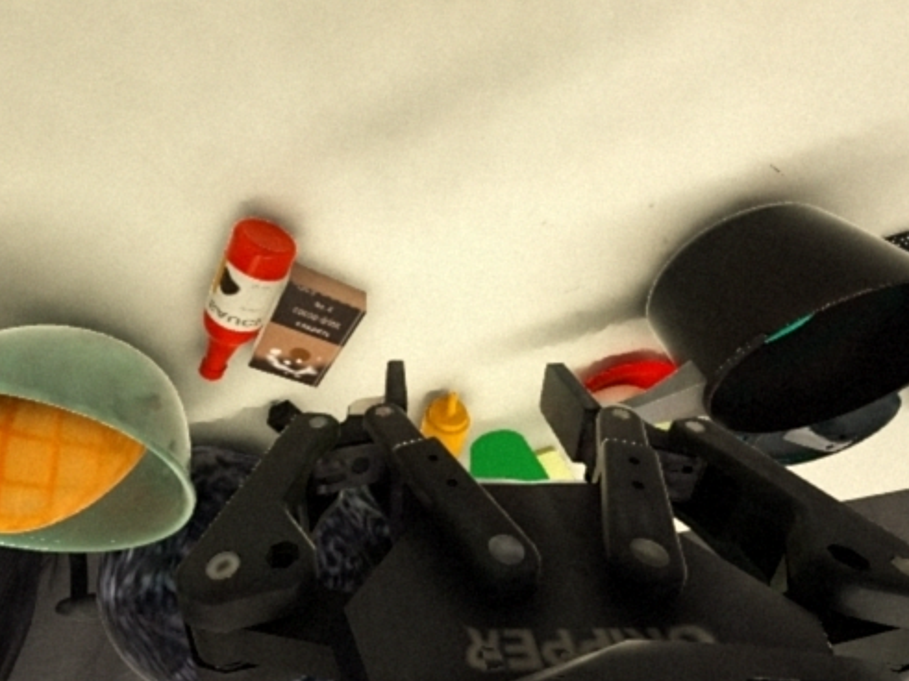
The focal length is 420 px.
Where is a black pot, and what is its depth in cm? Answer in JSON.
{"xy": [804, 378], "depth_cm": 26.1}
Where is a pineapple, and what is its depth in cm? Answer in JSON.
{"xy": [2, 441], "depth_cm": 18.5}
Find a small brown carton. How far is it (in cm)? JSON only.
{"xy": [298, 322], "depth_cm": 24.7}
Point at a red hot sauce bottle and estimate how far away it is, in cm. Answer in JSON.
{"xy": [234, 311], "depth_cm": 22.2}
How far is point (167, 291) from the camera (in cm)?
25.0
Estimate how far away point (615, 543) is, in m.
0.07
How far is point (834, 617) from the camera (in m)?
0.08
